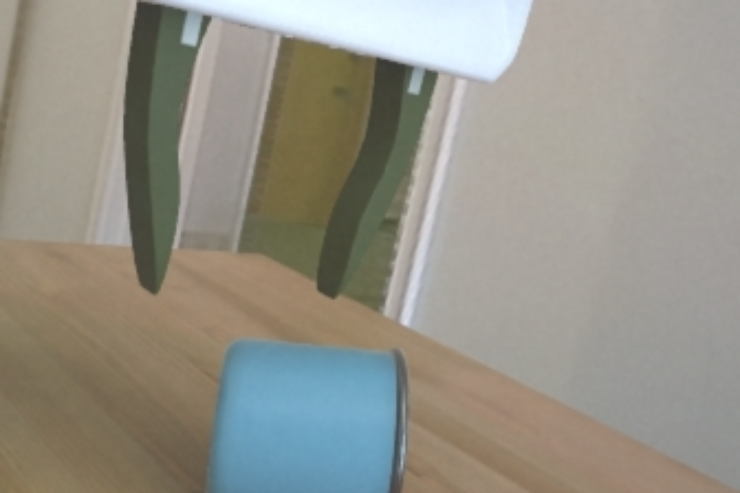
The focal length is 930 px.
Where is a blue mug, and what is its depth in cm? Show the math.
Pixel: (329, 428)
Edges: (209, 460), (404, 475)
Span in the image = √((404 − 209)² + (475 − 460)²) = 196 px
Physical span ≈ 8.0 cm
Distance = focal length × physical span ÷ span in the image = 930 × 8.0 ÷ 196 = 38.0 cm
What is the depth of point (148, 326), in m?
0.676
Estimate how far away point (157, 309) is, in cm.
72.5
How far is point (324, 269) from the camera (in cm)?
38.9
